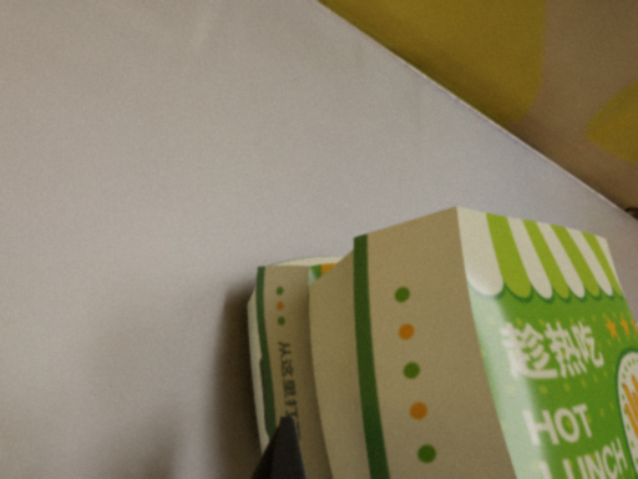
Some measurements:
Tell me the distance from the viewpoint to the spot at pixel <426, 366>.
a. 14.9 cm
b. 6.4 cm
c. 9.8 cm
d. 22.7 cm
c. 9.8 cm
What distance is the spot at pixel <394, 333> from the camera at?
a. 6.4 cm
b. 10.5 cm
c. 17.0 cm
b. 10.5 cm
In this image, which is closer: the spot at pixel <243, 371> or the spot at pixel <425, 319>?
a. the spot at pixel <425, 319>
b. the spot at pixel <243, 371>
a. the spot at pixel <425, 319>
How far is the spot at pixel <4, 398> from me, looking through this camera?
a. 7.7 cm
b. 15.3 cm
b. 15.3 cm
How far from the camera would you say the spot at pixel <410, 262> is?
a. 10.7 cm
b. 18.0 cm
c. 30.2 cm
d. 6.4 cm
a. 10.7 cm
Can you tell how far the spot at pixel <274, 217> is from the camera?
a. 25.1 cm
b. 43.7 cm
a. 25.1 cm
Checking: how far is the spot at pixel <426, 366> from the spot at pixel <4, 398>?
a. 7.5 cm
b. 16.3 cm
b. 16.3 cm
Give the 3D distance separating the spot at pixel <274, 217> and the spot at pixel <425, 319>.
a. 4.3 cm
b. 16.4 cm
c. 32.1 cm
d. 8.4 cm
b. 16.4 cm
